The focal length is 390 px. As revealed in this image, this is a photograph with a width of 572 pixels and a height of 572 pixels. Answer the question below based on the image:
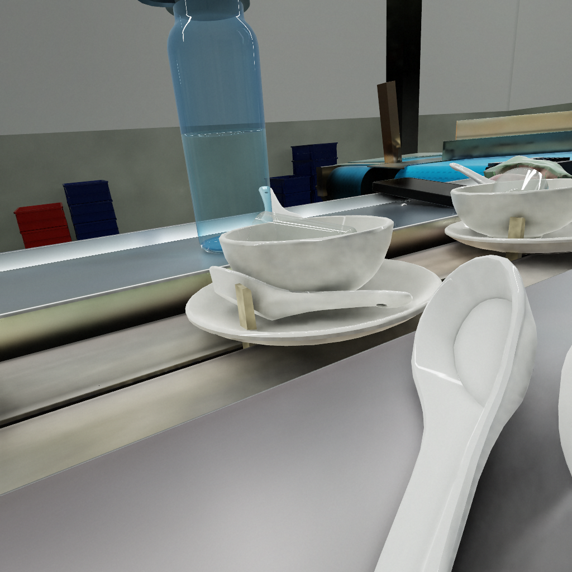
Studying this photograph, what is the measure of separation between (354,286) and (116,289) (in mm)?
163

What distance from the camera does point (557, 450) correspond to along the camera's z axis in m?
0.099

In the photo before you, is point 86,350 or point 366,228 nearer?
point 86,350

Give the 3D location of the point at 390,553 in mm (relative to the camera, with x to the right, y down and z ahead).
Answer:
(19, 49, 71)

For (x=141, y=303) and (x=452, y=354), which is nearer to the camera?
(x=452, y=354)

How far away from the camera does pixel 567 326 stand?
0.161 meters

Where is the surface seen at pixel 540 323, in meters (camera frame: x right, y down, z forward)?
(0.108, 0.016, 0.166)

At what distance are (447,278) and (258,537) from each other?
105mm

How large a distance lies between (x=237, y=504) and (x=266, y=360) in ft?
0.375

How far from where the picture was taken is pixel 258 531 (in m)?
0.086

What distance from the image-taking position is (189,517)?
9.1cm

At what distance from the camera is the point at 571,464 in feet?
0.264

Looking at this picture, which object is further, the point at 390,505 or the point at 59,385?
the point at 59,385

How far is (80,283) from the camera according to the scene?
29.3cm

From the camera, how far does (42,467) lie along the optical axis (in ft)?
0.476

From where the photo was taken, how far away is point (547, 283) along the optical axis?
20.8 cm

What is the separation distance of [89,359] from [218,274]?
0.091 metres
